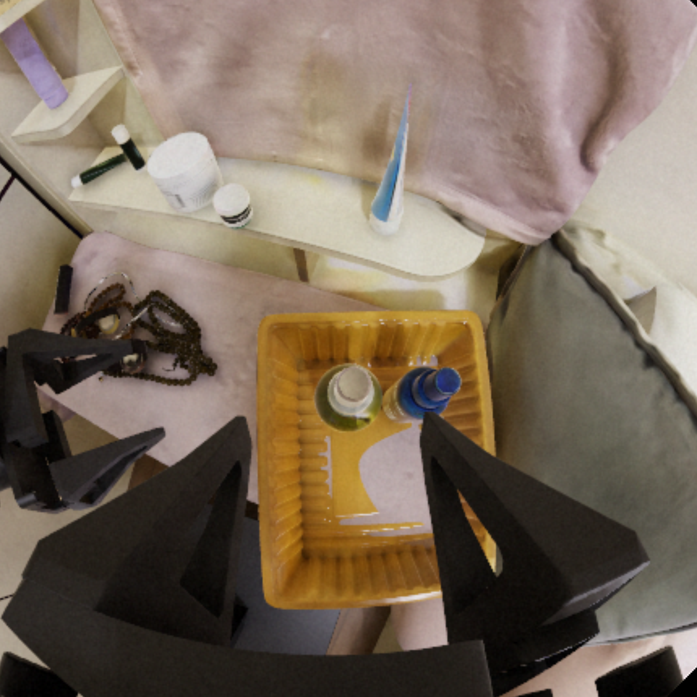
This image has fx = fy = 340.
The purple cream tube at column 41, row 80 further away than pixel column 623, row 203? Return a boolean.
False
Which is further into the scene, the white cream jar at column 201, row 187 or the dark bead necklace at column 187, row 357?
The dark bead necklace
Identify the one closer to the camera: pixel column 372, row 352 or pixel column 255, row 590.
Pixel column 372, row 352
